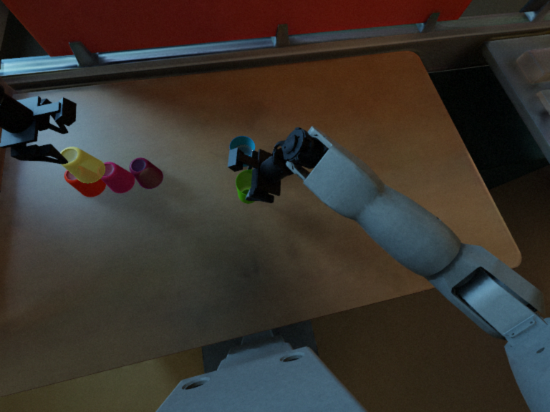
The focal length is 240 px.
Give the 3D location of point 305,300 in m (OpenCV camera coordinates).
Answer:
(0.086, 0.267, 0.695)

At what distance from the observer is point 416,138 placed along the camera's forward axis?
2.945 feet

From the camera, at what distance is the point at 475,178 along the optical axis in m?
0.86

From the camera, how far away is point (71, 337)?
62.6 centimetres

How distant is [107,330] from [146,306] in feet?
0.35

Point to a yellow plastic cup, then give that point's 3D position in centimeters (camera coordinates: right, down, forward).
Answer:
[78,167], at (-49.0, -9.7, 61.0)

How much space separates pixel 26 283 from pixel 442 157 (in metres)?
1.35

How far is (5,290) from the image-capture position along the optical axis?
2.131ft

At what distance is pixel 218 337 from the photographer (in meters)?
0.65

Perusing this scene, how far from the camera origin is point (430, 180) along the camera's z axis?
0.85 m

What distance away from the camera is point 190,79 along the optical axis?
35.89 inches

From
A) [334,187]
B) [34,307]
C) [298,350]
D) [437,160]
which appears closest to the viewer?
[298,350]

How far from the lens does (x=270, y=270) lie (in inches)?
28.08

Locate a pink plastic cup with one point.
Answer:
[126,181]

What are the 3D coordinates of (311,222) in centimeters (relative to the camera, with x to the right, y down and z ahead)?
(11.4, 5.1, 76.9)

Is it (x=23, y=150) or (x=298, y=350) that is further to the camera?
(x=23, y=150)

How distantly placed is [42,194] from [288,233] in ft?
2.47

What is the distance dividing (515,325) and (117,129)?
109.6 centimetres

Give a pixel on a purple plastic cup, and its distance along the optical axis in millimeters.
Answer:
(140, 172), 692 millimeters
